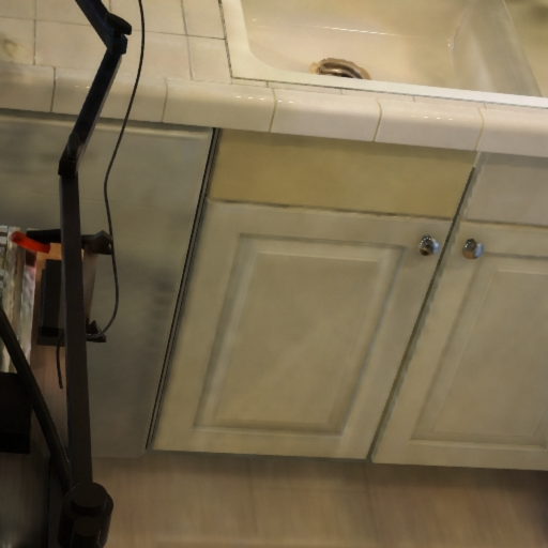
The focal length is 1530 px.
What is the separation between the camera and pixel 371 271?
2.477m

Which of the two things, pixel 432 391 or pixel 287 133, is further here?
pixel 432 391

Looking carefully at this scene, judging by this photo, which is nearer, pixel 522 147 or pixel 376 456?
pixel 522 147

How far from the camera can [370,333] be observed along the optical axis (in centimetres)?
258.8

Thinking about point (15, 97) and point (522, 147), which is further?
point (522, 147)

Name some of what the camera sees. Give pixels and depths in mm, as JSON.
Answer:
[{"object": "base cabinet door", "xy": [294, 351], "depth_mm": 2589}]

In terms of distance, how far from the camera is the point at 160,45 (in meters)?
2.249

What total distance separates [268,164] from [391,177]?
194 millimetres

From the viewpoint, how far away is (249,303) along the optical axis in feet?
8.195

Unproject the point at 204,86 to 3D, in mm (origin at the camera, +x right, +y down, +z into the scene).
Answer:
(-99, -269, 2192)

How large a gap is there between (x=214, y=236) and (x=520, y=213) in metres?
0.486

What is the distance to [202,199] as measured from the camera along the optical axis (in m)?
2.359

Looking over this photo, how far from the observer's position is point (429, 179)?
7.718ft

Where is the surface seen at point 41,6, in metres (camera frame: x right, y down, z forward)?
(-0.344, -0.395, 2.261)

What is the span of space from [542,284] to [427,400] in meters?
0.324

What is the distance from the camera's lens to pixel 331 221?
7.844 ft

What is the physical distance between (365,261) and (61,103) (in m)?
0.586

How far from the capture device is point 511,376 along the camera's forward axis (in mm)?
2686
